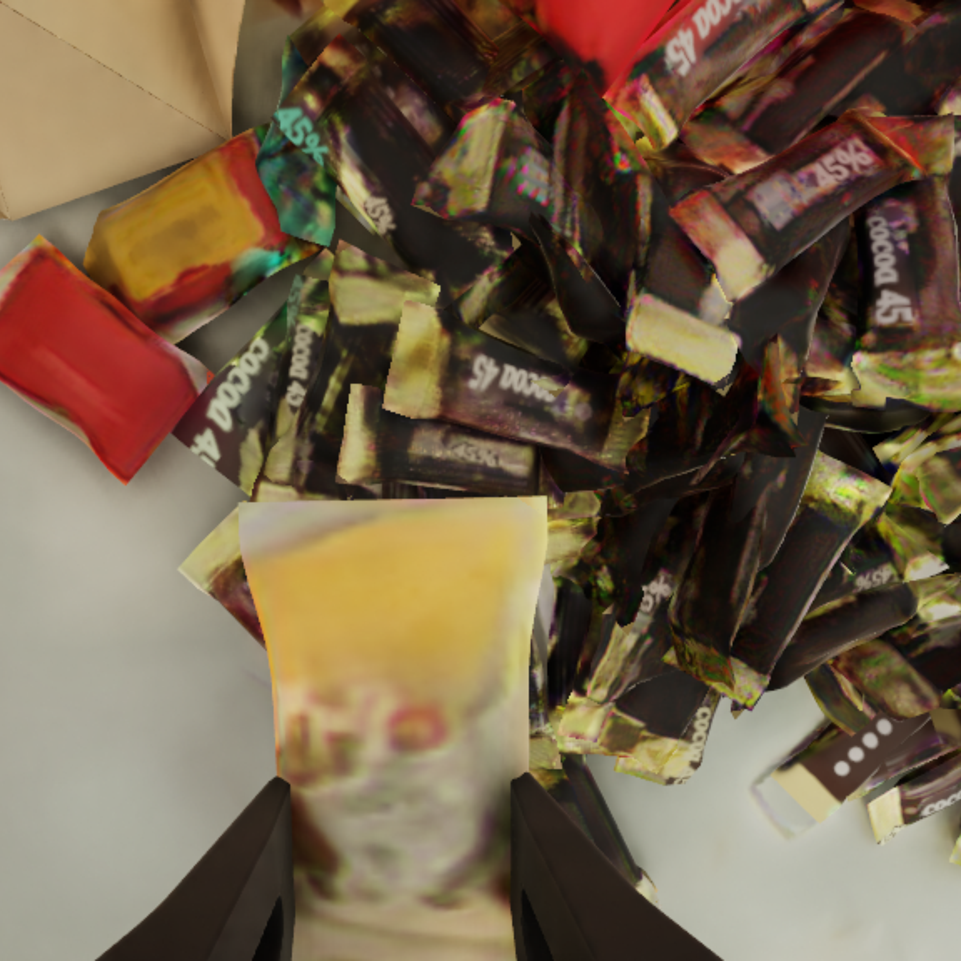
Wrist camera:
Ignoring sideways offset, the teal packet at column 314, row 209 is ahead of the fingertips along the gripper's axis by 5 inches.
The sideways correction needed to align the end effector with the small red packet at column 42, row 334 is 4 inches left.
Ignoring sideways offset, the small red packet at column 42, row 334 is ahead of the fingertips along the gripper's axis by 4 inches.
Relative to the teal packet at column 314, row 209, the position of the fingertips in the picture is lower.
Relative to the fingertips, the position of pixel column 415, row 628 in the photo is higher.
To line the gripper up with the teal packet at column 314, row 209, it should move 1 inch left and 3 inches up.
